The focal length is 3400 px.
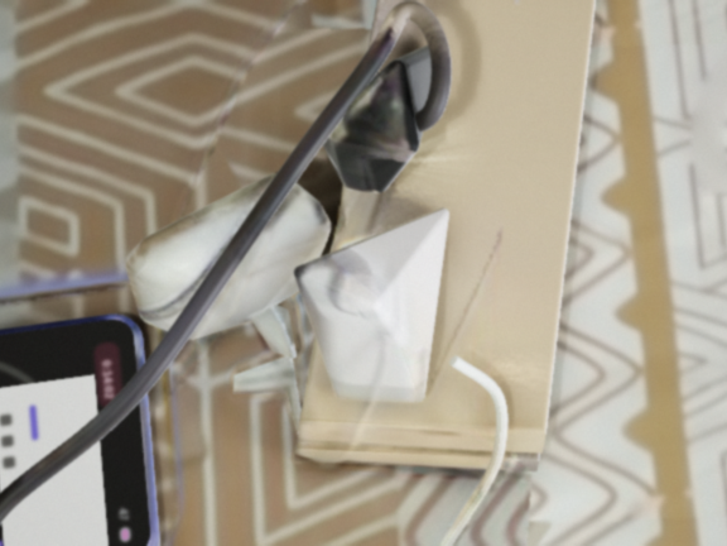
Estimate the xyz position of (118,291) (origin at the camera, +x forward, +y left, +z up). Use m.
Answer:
(1.017, 0.073, -0.005)

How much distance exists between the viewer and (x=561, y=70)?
1.025m

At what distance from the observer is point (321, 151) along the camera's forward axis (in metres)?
1.039

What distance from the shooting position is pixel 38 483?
0.926 m

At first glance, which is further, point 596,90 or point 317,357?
point 596,90

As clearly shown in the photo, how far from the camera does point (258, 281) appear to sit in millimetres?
980

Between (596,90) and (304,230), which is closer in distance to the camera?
(304,230)

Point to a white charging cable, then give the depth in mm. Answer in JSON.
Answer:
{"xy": [500, 446], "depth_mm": 962}

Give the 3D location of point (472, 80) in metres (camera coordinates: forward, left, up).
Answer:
(1.022, -0.033, 0.058)

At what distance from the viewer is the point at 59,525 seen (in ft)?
3.189

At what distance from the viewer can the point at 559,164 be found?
1011 mm

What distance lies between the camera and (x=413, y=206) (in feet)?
3.292

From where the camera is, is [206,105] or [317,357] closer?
[317,357]

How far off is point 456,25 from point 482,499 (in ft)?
0.480

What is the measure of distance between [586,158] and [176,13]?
13.6 cm

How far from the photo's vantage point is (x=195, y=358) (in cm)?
100.8

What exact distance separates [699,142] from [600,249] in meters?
0.049

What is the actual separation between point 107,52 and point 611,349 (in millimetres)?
182
